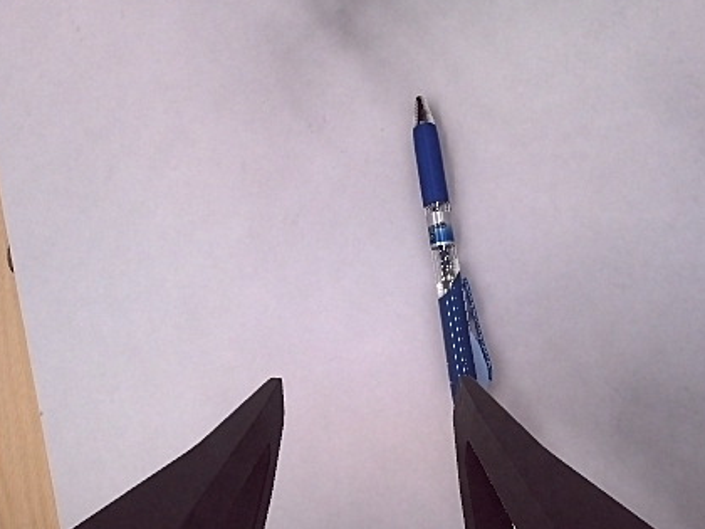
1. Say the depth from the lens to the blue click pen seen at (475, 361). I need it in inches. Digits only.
6.9
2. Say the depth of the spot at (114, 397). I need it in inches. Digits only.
10.5
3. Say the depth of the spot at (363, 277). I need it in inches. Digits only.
8.3
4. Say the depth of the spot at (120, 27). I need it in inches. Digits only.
12.8
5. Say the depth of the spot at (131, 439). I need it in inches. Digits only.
10.1
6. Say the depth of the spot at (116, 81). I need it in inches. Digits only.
12.4
